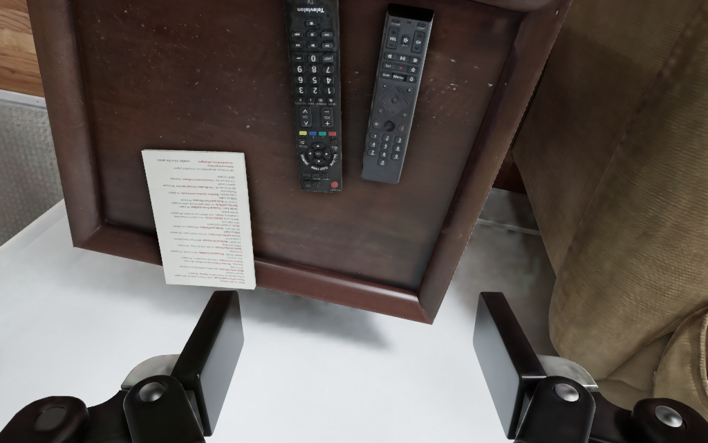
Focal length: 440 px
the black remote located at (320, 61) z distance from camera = 44 cm
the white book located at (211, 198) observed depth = 55 cm
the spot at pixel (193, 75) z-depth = 48 cm
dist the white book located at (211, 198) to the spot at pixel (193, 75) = 15 cm
